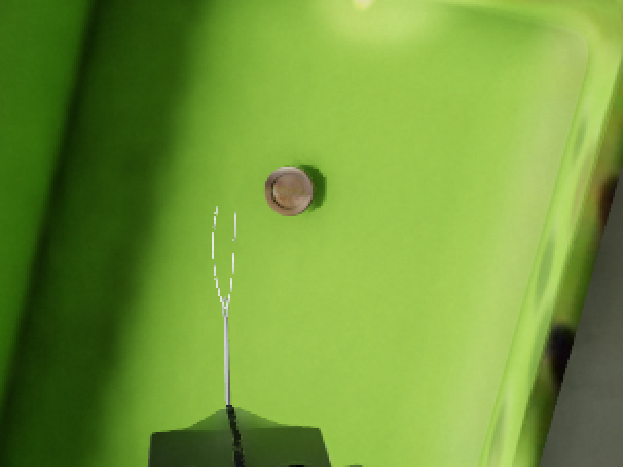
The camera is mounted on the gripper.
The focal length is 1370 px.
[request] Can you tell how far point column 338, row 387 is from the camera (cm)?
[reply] 30.3
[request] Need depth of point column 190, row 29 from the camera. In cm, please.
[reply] 30.3
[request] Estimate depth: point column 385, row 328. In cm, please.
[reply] 30.0
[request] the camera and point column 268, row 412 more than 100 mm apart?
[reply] yes
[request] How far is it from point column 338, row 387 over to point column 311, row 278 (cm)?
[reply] 2.5
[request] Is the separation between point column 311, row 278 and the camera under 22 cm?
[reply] no
